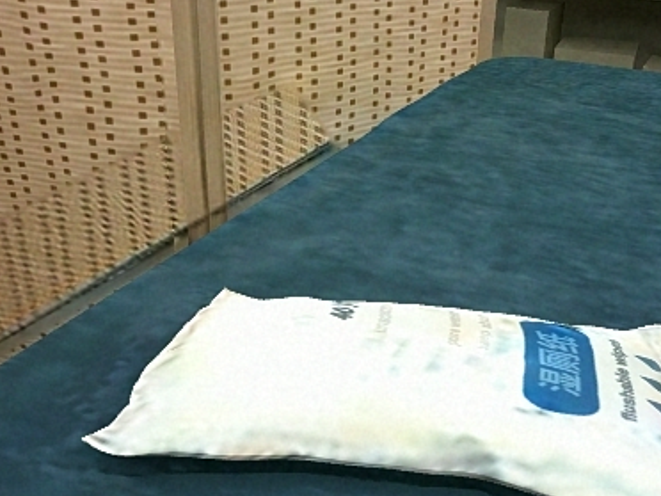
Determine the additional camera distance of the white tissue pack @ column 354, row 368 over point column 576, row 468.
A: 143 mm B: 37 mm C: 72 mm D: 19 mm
B
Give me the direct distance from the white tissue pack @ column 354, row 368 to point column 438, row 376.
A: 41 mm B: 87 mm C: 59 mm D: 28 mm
D
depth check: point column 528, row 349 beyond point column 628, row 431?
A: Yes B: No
A
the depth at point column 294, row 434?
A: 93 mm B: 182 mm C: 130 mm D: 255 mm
D
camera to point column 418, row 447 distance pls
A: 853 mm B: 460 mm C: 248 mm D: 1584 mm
C
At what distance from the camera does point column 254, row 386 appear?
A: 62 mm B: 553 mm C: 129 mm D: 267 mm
D
